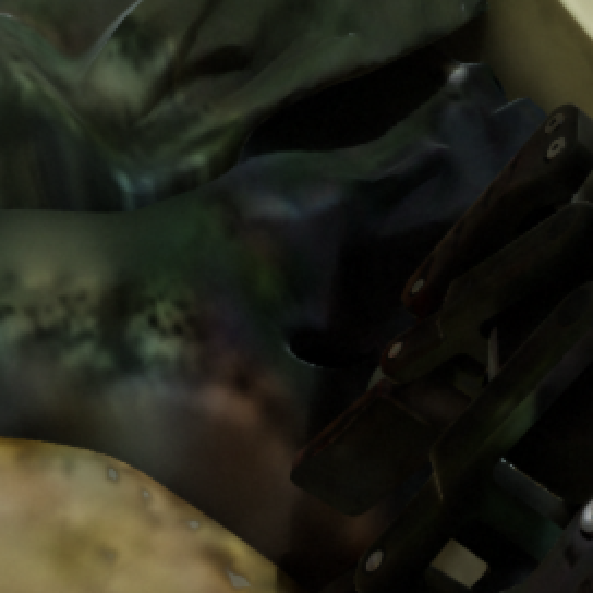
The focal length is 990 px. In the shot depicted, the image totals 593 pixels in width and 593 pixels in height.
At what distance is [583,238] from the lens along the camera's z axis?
6.63 inches

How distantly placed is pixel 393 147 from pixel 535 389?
17.8 centimetres

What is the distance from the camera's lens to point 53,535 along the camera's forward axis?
28.4cm

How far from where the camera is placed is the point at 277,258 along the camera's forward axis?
1.007ft

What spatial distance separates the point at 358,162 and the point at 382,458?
116 mm

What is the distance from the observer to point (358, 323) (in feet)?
1.055

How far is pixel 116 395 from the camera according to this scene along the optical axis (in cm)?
29.3

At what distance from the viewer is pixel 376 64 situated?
11.44 inches

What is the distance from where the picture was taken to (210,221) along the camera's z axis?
0.972ft

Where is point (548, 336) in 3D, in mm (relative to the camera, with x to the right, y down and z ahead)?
(40, 6, 155)

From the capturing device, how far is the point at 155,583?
281 millimetres

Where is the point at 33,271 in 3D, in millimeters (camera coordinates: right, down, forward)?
(-73, -7, 285)

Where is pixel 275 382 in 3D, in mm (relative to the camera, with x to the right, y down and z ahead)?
(-6, 26, 296)

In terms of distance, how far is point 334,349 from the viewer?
1.095 feet
